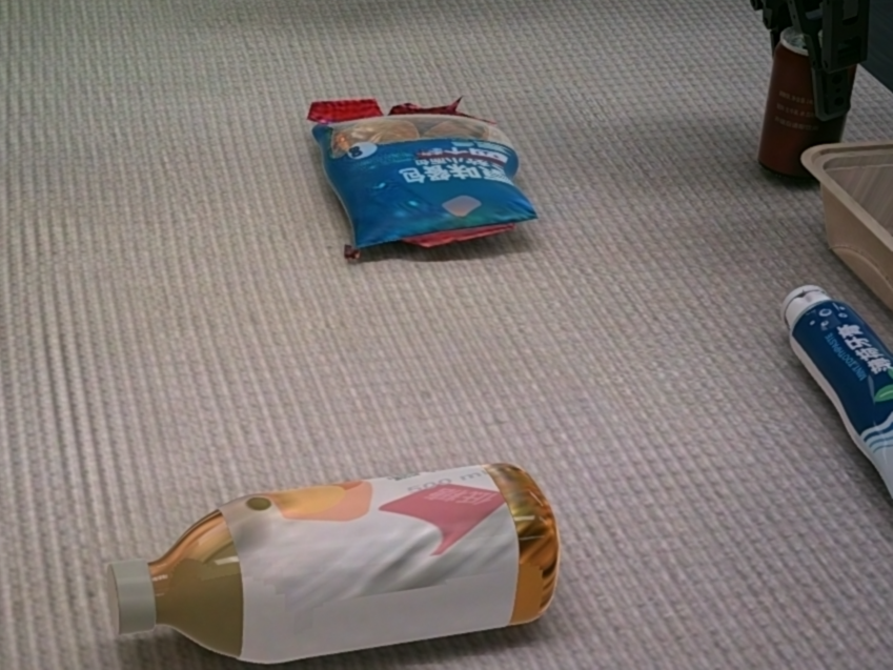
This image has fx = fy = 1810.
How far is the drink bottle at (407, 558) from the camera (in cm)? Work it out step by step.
True size ≈ 16.9 cm
Opposite edges: (154, 593), (559, 538)
Apparent size = √((559 − 154)² + (593 − 538)²) = 409 px
Distance from the camera = focal length × true size / apparent size = 1810 × 16.9 / 409 = 74.8 cm
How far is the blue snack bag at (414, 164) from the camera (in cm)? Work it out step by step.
True size ≈ 12.3 cm
Opposite edges: (329, 182), (514, 145)
Apparent size = √((514 − 329)² + (182 − 145)²) = 189 px
Distance from the camera = focal length × true size / apparent size = 1810 × 12.3 / 189 = 117.8 cm
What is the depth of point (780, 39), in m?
1.149
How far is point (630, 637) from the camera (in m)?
0.784
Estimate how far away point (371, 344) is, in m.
0.985
